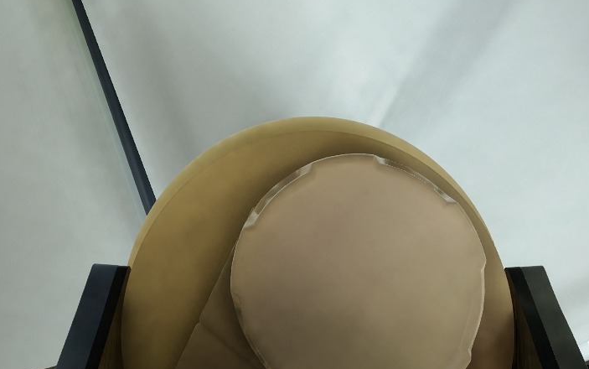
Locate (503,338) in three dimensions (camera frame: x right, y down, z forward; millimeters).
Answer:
(36, 27, 141)

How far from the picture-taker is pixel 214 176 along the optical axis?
0.145 m

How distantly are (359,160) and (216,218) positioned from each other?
0.113 feet

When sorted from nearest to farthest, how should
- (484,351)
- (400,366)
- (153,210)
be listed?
(400,366) < (484,351) < (153,210)

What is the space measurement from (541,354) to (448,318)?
0.082 ft

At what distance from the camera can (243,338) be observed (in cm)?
13.6

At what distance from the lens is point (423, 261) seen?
0.118m

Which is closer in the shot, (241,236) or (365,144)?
(241,236)

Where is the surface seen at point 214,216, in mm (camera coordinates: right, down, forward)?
(-14, 6, 143)

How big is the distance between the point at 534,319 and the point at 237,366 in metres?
0.051

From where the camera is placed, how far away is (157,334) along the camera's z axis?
142mm

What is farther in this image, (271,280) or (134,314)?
(134,314)

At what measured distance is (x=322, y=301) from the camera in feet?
0.387

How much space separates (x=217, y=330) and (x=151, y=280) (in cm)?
1.6

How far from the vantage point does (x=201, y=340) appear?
0.136m

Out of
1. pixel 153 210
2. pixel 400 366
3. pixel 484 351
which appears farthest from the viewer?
pixel 153 210

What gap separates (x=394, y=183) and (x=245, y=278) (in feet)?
0.085

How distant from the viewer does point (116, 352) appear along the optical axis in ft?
0.468

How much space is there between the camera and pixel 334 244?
0.388ft

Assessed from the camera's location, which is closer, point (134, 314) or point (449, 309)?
point (449, 309)

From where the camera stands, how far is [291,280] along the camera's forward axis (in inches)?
4.65

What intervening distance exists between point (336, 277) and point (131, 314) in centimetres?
4.4

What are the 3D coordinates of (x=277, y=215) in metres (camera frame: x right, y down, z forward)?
(-0.002, 0.005, 0.119)
